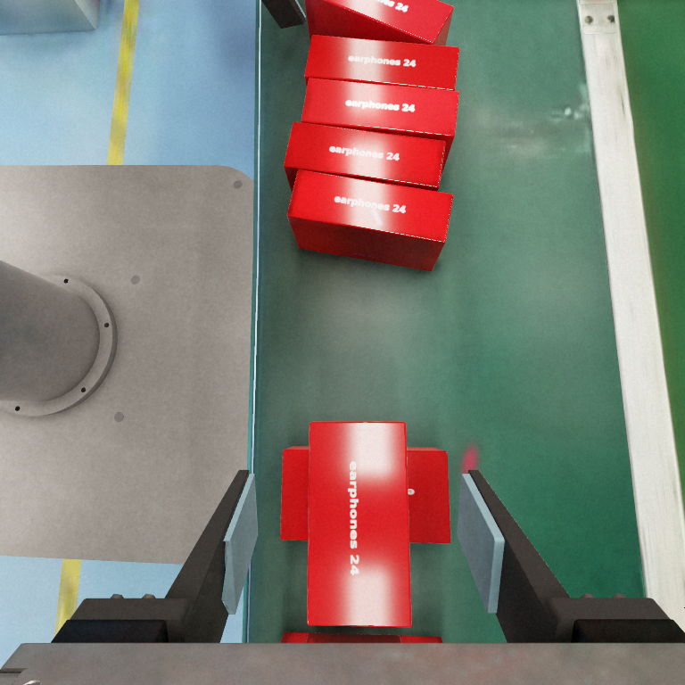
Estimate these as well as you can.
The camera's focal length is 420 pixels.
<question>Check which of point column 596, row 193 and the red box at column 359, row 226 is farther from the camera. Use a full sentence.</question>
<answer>Between point column 596, row 193 and the red box at column 359, row 226, the object deeper in the scene is point column 596, row 193.</answer>
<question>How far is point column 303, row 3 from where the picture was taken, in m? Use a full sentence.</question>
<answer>The camera sees point column 303, row 3 at a depth of 0.433 m.</answer>
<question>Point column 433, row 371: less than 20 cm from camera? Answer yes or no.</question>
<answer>No.</answer>
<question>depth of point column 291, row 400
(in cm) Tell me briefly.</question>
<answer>Point column 291, row 400 is at a depth of 36.2 cm.</answer>
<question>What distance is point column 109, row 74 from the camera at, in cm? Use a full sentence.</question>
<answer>Point column 109, row 74 appears at a camera distance of 114.0 cm.</answer>
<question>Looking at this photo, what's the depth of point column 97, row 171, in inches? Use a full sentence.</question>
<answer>From the lens, point column 97, row 171 is about 24.2 in away.</answer>
